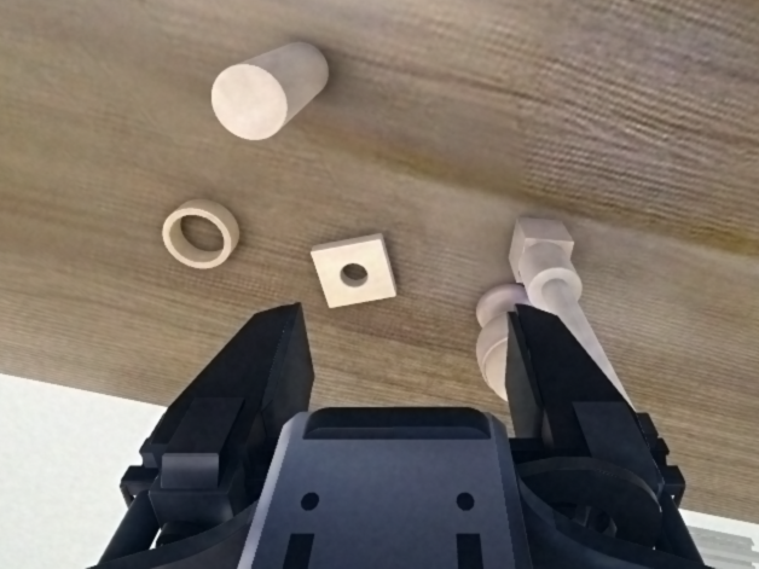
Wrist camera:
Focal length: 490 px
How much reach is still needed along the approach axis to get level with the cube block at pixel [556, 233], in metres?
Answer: Close to 0.153 m.
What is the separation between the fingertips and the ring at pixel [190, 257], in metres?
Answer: The gap is 0.224 m.
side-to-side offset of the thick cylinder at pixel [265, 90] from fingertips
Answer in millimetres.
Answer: For the thick cylinder at pixel [265, 90]: 56 mm to the left.
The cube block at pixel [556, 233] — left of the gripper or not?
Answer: No.
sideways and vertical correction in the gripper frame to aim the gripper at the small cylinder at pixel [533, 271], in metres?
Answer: In gripper coordinates, pointing the fingers straight at the small cylinder at pixel [533, 271] calls for a shift of 0.062 m to the right and 0.052 m down.
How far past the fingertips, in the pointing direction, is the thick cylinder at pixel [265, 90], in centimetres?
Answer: Looks like 8.5 cm.
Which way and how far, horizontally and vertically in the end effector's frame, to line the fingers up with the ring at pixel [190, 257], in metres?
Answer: The sideways and vertical offset from the gripper's axis to the ring at pixel [190, 257] is 0.141 m to the left and 0.067 m down.
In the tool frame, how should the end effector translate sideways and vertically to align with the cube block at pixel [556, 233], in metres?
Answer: The sideways and vertical offset from the gripper's axis to the cube block at pixel [556, 233] is 0.082 m to the right and 0.046 m down.
